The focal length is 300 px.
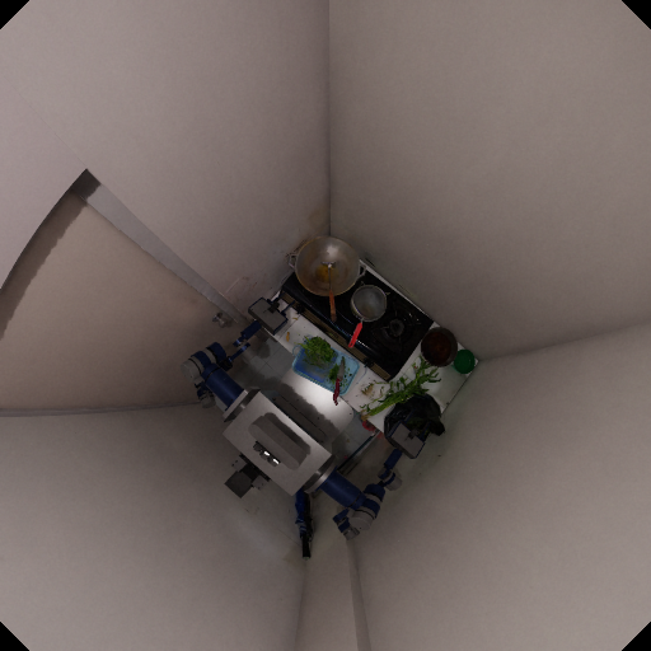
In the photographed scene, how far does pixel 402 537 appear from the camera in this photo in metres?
0.835

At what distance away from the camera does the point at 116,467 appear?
2.597ft

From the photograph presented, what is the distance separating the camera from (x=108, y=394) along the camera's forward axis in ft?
3.147

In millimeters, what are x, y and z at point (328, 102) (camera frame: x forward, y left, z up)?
(735, -9, 667)

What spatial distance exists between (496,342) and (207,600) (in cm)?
145.5

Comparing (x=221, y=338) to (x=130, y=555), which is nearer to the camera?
(x=130, y=555)

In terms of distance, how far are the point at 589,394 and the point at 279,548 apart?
1.336 meters

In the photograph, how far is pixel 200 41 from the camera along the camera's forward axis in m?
0.324

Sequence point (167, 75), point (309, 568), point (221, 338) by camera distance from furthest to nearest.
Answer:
1. point (221, 338)
2. point (309, 568)
3. point (167, 75)

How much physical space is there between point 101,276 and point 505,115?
3.283 ft

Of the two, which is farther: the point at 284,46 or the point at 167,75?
the point at 284,46

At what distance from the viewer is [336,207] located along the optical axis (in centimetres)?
130.8

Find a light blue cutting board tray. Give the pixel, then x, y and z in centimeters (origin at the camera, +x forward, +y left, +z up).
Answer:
[354,370], at (148.7, -14.2, -22.4)

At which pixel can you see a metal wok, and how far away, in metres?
(310, 267), 1.433 metres

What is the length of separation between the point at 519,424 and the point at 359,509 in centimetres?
57.0

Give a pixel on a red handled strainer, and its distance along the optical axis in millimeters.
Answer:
(370,299), 1382 millimeters

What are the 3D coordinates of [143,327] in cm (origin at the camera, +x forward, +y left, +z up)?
(92.4, 63.5, -0.7)

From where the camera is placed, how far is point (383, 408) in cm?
142.9

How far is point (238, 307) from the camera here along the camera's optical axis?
1.297 m

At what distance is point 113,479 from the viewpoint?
2.396ft
